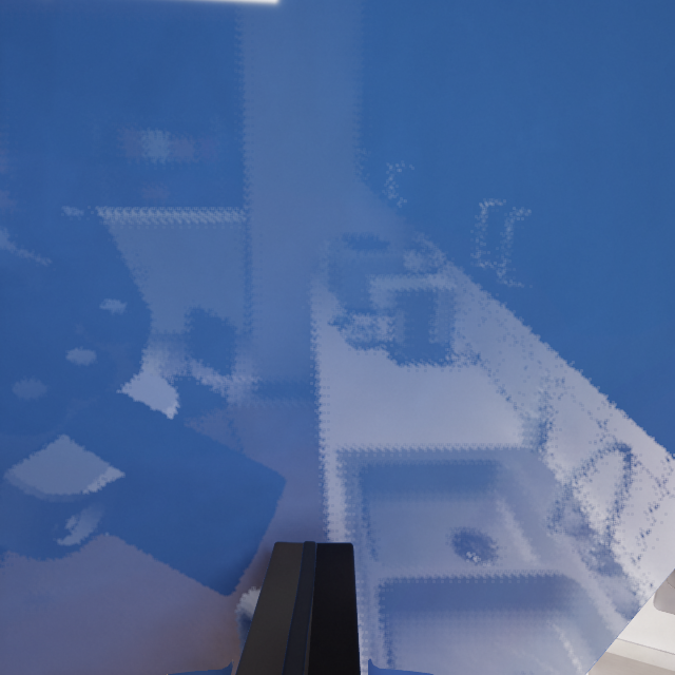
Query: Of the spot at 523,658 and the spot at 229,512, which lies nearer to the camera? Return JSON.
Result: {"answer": "spot at 229,512"}
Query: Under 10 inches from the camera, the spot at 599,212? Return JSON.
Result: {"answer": true}
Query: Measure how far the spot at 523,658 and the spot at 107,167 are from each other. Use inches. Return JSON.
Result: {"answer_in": 8.2}
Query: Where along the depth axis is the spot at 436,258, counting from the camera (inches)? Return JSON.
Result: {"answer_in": 3.3}
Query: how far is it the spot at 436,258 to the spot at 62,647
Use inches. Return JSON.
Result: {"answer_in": 3.0}
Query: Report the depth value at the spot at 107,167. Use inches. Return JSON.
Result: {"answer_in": 1.9}
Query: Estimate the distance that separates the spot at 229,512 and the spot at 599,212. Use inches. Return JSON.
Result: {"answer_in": 3.9}
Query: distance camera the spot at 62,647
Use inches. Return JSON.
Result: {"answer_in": 2.5}
